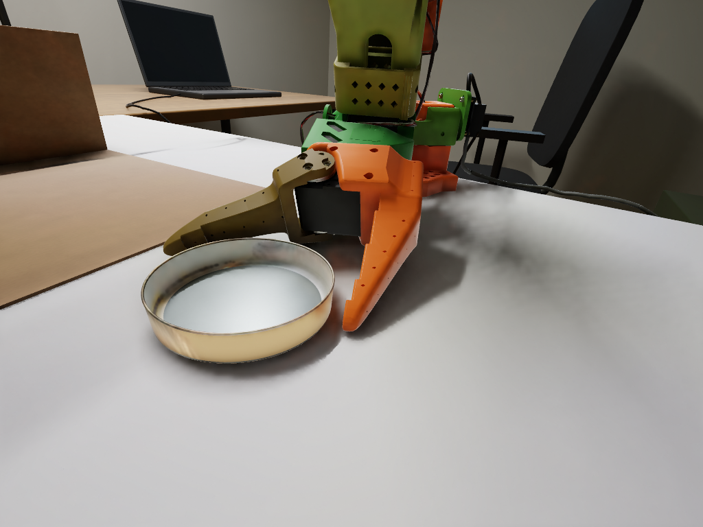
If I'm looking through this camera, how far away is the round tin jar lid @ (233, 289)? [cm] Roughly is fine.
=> 16 cm
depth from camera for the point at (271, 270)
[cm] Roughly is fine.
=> 18 cm
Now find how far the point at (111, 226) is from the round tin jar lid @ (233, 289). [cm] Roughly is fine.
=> 11 cm
